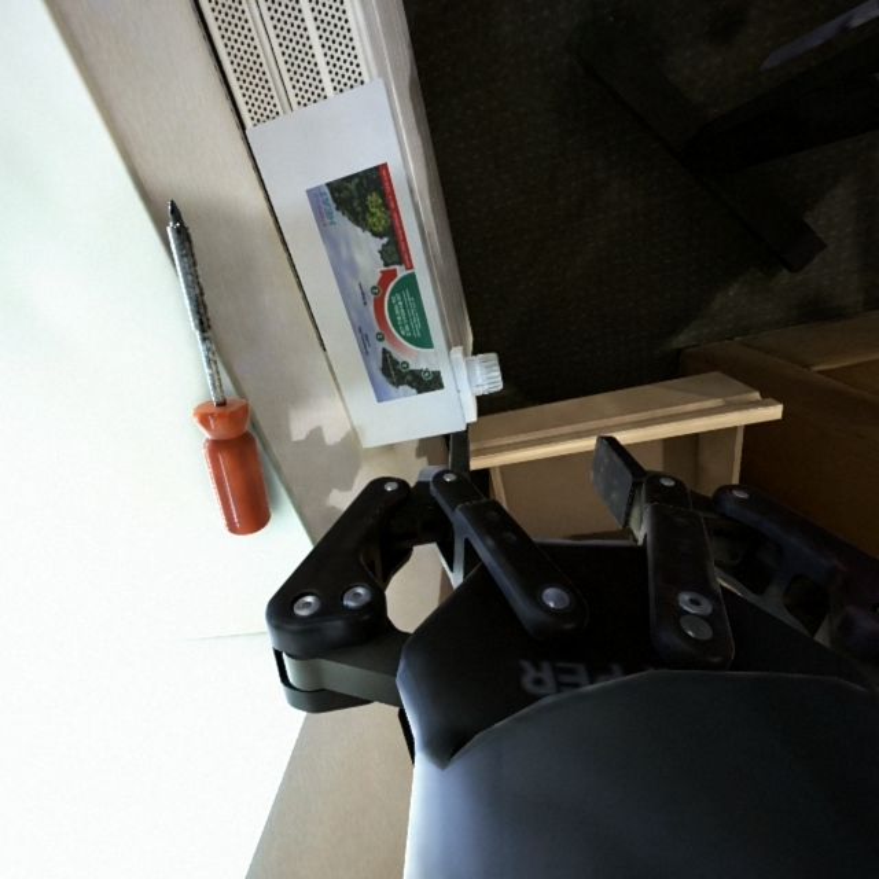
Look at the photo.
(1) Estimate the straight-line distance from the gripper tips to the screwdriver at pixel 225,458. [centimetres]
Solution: 17 cm.
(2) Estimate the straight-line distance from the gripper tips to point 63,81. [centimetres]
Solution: 27 cm.
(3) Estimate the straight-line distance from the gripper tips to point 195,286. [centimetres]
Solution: 18 cm.
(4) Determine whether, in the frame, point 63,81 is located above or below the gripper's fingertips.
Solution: Above.
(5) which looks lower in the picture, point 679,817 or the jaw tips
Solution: Point 679,817.
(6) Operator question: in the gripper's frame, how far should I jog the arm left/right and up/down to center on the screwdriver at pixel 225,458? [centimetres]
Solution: 17 cm left and 3 cm down.
